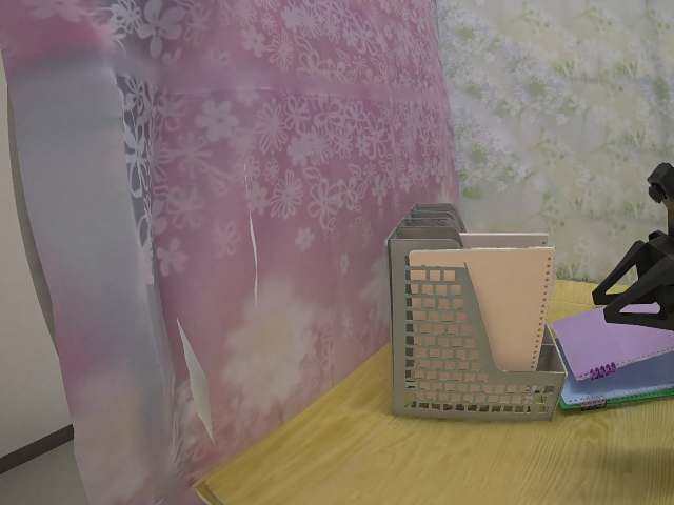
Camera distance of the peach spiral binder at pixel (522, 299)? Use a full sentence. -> The z-distance from the camera to the peach spiral binder at pixel (522, 299) is 15.5 inches.
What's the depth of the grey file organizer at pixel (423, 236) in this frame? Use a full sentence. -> The grey file organizer at pixel (423, 236) is at a depth of 19.3 inches.
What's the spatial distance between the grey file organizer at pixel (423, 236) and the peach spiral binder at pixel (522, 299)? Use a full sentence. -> The grey file organizer at pixel (423, 236) and the peach spiral binder at pixel (522, 299) are 6.6 inches apart.
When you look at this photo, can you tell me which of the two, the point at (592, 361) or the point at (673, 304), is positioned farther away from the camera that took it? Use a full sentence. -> Between the point at (673, 304) and the point at (592, 361), the one that lies farther from the camera is the point at (592, 361).
